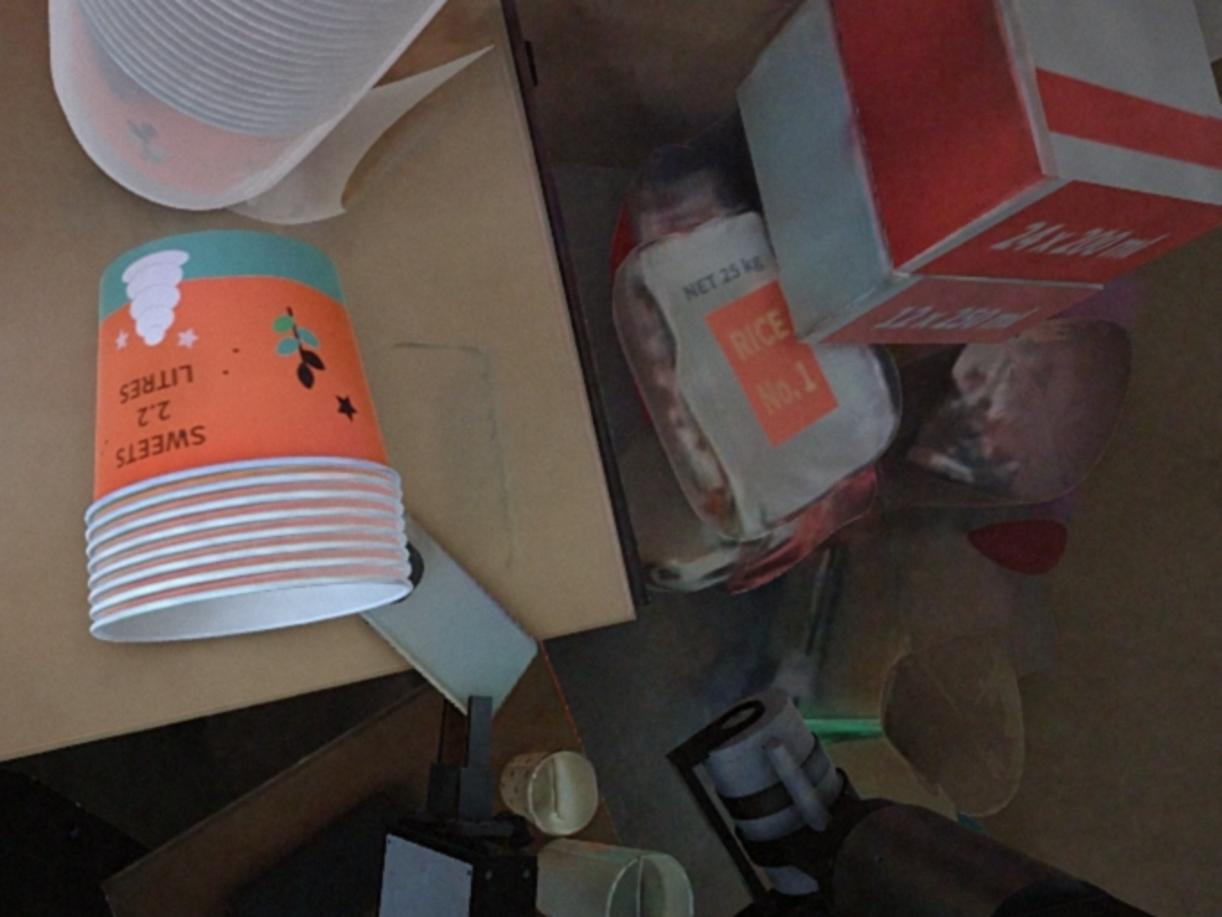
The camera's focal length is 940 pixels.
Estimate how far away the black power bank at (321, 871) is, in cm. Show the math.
Physical size ≈ 7.4 cm
Opposite edges: (297, 838), (351, 913)
Size in pixels = √((351 − 297)² + (913 − 838)²) = 92 px
Depth = focal length × physical size ÷ size in pixels = 940 × 7.4 ÷ 92 = 75.6 cm
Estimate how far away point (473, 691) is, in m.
0.66
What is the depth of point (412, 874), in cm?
63.1
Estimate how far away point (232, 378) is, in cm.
46.5
